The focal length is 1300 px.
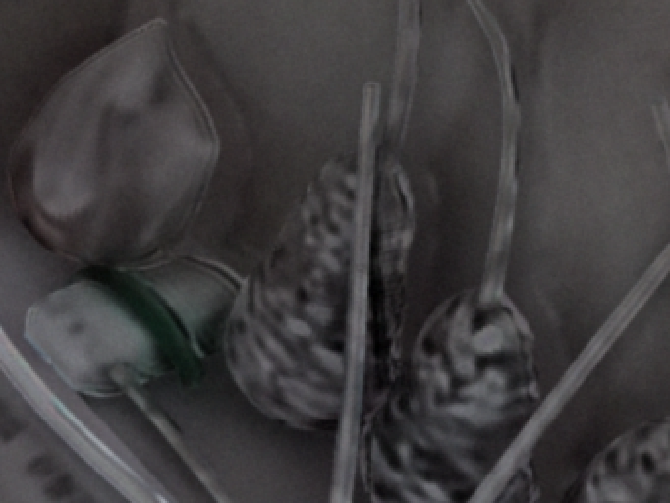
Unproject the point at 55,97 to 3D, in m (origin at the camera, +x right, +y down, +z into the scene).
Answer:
(-0.125, -0.069, 0.589)

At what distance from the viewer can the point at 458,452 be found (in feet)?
1.572

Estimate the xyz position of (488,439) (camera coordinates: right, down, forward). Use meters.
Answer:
(0.056, 0.069, 0.475)

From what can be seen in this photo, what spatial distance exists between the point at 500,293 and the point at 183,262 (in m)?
0.170

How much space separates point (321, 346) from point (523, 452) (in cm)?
9.8

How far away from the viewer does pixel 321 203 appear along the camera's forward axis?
0.506 metres

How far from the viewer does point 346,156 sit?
19.98 inches

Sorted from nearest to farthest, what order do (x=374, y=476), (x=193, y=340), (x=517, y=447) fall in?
(x=517, y=447)
(x=374, y=476)
(x=193, y=340)

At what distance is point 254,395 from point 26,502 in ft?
0.343

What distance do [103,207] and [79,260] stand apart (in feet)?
0.135

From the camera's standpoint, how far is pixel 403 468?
1.606 feet

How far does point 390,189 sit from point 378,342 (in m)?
0.064

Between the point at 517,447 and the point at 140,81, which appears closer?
the point at 517,447

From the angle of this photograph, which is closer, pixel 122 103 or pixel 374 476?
pixel 374 476

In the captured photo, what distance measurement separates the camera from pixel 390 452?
1.622 feet

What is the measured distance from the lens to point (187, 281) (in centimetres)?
57.1

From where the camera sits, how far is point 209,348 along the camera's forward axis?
555 millimetres

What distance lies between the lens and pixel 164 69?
56.9cm

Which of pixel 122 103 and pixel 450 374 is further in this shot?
pixel 122 103

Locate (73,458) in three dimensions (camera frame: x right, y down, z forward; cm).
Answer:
(-9.8, 7.8, 49.5)

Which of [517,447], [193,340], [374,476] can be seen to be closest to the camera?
[517,447]

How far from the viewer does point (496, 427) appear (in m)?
0.473

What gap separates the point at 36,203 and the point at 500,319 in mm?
219
